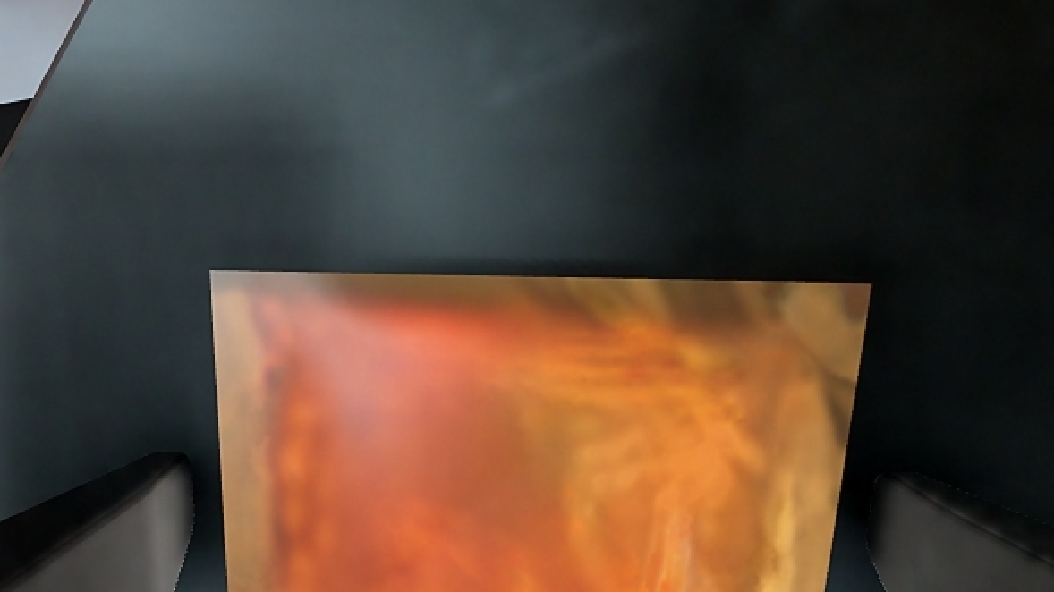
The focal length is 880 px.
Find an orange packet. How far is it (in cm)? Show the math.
Position in the image: (448, 435)
Edges: (224, 501), (837, 513)
Size in pixels = √((837 − 224)² + (513 − 501)²) = 613 px
Real size ≈ 7.3 cm
Depth = focal length × real size / size in pixels = 880 × 7.3 / 613 = 10.5 cm
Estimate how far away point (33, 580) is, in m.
0.07
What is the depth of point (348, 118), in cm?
9.8
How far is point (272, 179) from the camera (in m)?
0.10
